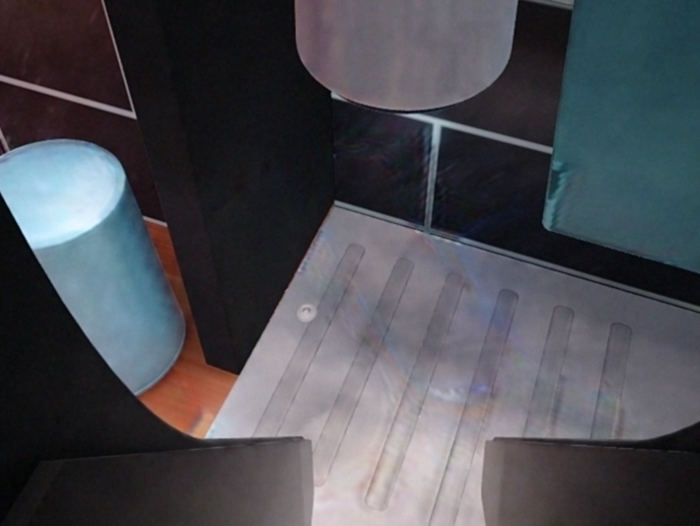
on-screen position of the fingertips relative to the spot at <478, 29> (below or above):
below
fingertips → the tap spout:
6.7 centimeters
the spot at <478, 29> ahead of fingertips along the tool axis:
1.7 centimeters
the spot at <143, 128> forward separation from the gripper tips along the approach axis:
6.2 centimeters
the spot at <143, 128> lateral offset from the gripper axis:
5.3 centimeters to the left
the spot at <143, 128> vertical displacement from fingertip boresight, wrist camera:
3.3 centimeters up
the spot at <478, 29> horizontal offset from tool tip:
1.1 centimeters to the right
